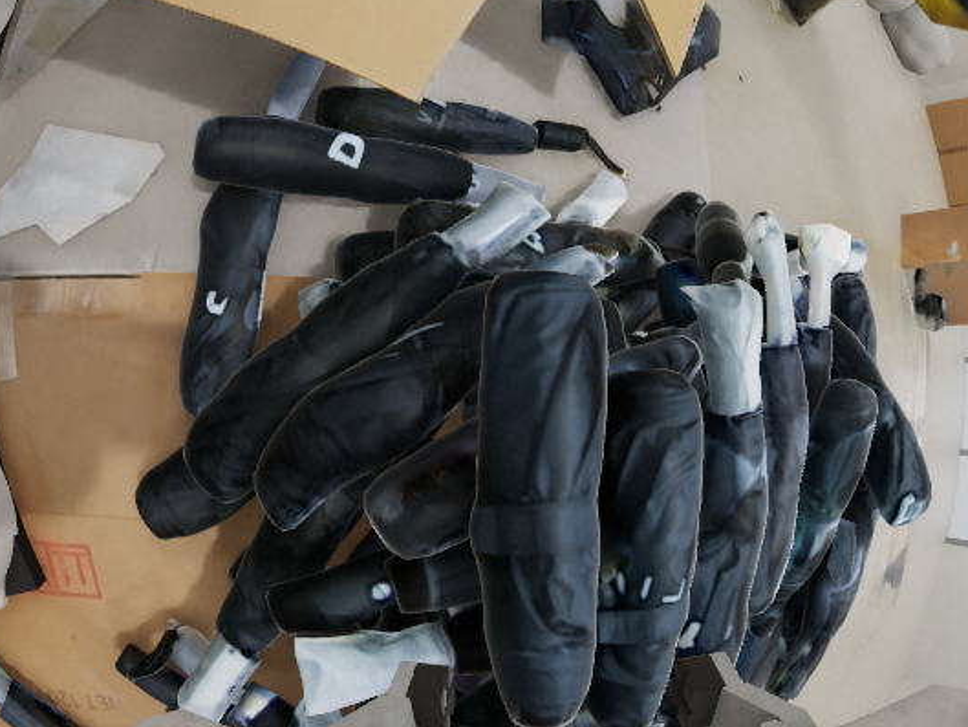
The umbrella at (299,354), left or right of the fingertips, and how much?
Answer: left by 14.1 cm
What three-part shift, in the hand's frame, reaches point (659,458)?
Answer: right by 5.1 cm; up by 4.0 cm; forward by 9.8 cm
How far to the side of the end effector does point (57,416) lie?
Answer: left by 38.4 cm
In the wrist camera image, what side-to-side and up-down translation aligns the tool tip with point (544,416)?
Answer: left by 0.5 cm; up by 6.7 cm
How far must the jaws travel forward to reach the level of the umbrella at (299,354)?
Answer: about 13.0 cm
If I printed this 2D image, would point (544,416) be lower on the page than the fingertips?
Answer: no
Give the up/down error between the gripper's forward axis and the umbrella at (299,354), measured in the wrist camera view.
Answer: up by 8.7 cm
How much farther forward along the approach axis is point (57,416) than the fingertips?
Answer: about 10.9 cm
